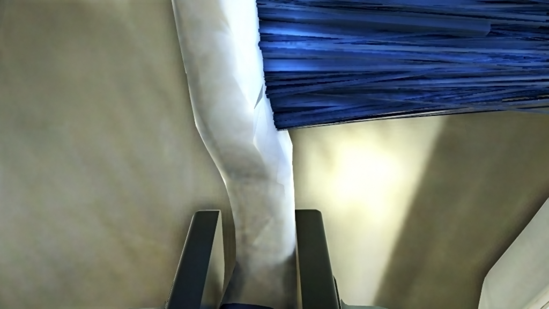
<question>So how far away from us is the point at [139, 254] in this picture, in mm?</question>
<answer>Close to 110mm.</answer>
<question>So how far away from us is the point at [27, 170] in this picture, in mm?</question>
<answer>Close to 99mm.</answer>
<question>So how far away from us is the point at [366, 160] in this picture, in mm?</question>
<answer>Close to 108mm.</answer>
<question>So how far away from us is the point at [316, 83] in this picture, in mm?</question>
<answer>Close to 68mm.</answer>
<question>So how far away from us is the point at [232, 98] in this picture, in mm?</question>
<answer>Close to 61mm.</answer>
